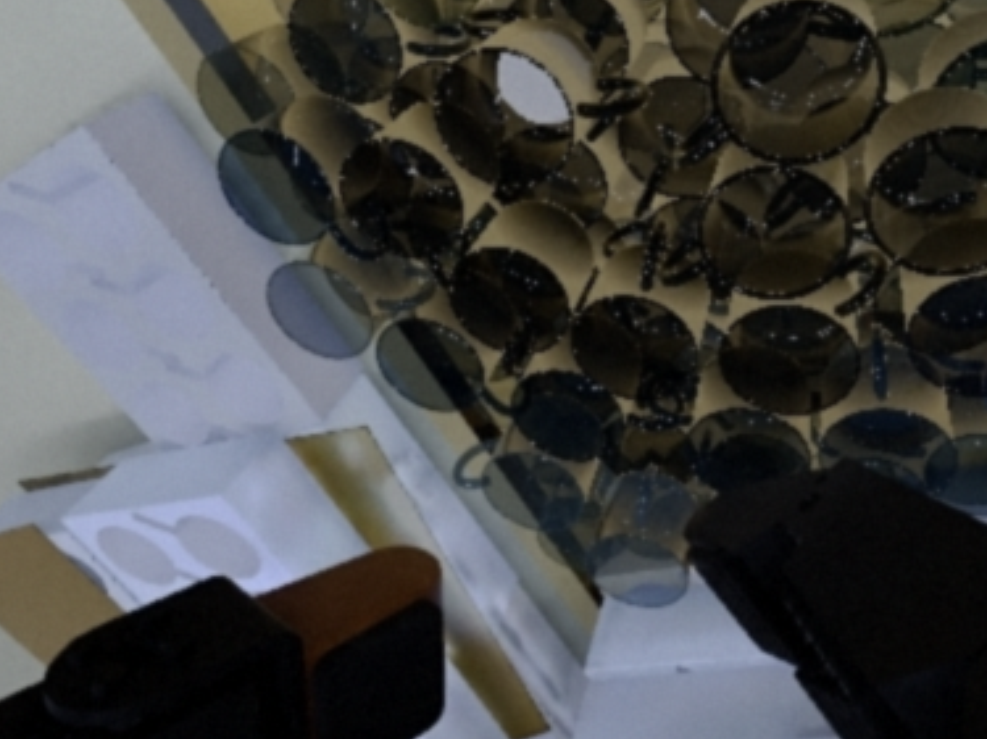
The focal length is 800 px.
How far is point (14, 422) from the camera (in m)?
0.692
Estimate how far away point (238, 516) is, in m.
0.469
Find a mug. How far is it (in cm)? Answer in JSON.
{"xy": [530, 479], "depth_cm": 43.7}
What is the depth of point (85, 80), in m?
0.472
